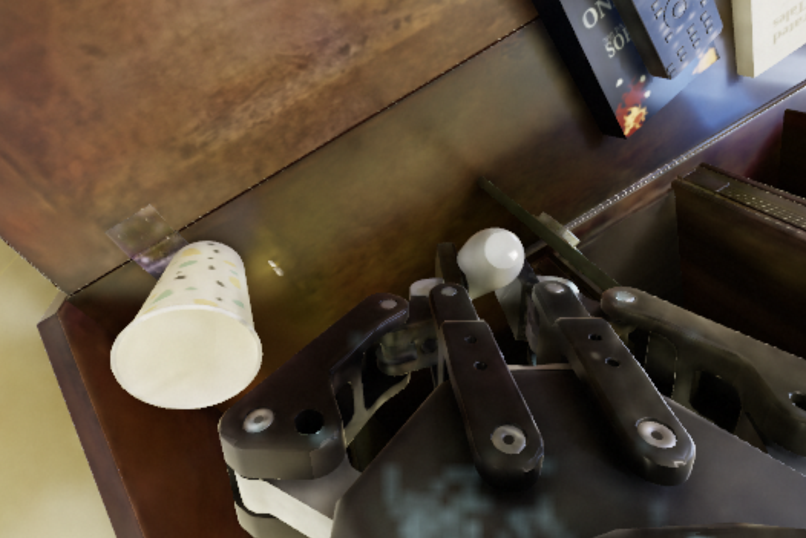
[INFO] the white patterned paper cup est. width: 9 cm
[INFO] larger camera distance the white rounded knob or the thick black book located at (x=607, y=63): the thick black book
